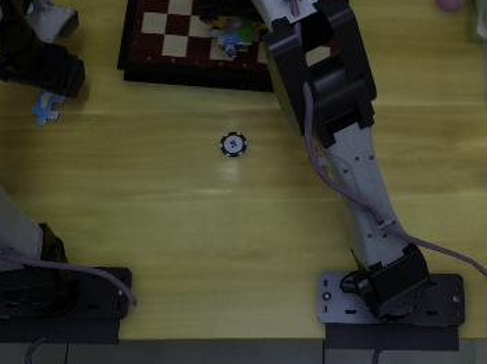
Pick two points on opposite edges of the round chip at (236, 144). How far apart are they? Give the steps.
Physical size ~ 4.1 cm
Edges: (220, 144), (247, 144)
Size in pixels = 247 - 220 = 27 px
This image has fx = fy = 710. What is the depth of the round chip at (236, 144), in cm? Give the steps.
Depth = focal length * physical size / size in pixels = 710 * 4.1 / 27 = 107.8 cm
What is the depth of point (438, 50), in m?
1.125
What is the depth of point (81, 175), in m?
1.046
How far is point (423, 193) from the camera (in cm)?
104.0
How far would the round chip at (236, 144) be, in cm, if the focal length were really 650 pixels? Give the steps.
Depth = focal length * physical size / size in pixels = 650 * 4.1 / 27 = 98.7 cm
